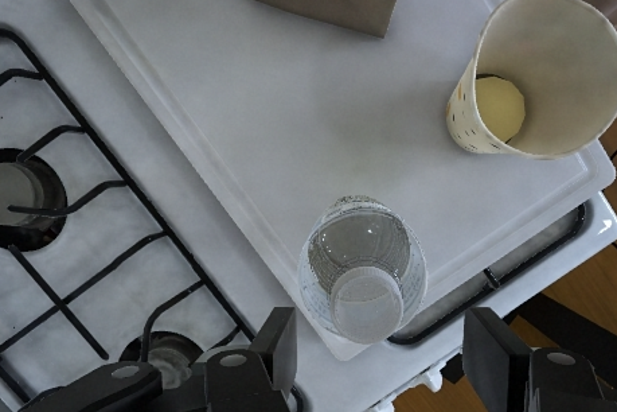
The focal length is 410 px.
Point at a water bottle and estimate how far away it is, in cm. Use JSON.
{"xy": [377, 247], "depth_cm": 17.0}
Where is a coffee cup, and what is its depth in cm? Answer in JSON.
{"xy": [577, 69], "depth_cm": 25.6}
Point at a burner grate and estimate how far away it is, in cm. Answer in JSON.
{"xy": [47, 138], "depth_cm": 34.5}
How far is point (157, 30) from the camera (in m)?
0.320
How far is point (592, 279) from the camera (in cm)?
136.4
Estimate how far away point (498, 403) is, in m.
0.100
